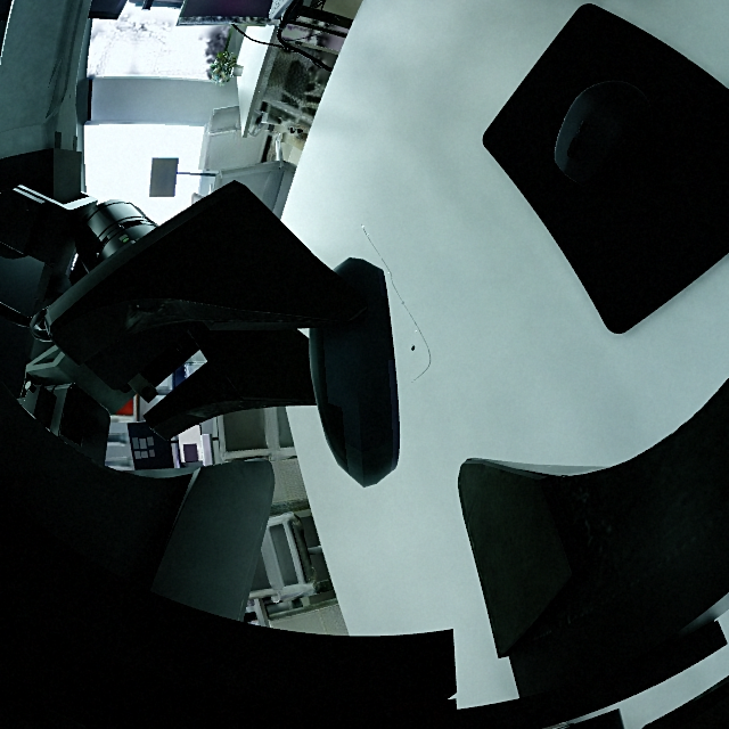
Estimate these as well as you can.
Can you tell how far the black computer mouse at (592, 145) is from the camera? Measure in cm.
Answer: 20.5 cm.
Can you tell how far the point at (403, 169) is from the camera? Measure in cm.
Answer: 47.9 cm.
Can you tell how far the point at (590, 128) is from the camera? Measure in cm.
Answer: 20.0 cm.
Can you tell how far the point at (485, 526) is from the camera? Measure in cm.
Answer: 8.9 cm.
